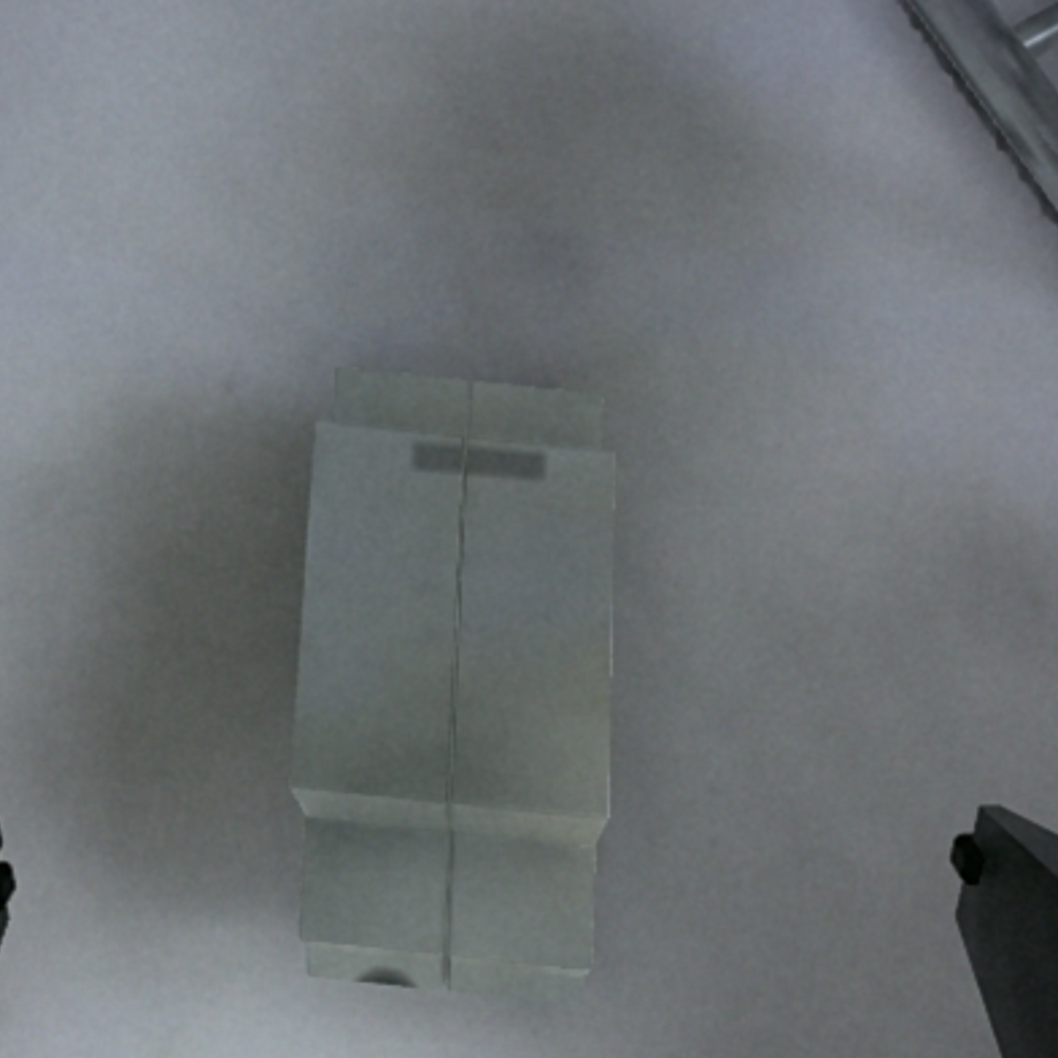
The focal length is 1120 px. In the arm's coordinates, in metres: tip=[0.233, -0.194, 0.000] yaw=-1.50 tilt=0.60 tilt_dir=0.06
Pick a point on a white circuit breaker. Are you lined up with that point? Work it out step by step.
White circuit breaker: pixel (400, 694)
Spot straight below the gripper: (481, 865)
Gap right in the image ≈ -0.009 m
Gap up in the image ≈ 0.017 m
Image right, in the arm's axes = (cos(yaw), sin(yaw)) = (cos(-1.50), sin(-1.50)) = (0.071, -0.997)
Image up, in the arm's axes = (-sin(yaw), cos(yaw)) = (0.997, 0.071)
Move = gap right × image right + gap up × image up = -0.009 × (0.071, -0.997) + 0.017 × (0.997, 0.071) = (0.016, 0.010) m
Target = tip + move = (0.233, -0.194) + (0.016, 0.010) = (0.249, -0.184) m
Length of the move = √(0.016² + 0.010²) = 0.019 m
Lined up (within 0.02 m)? 0.019 < 0.02, so yes
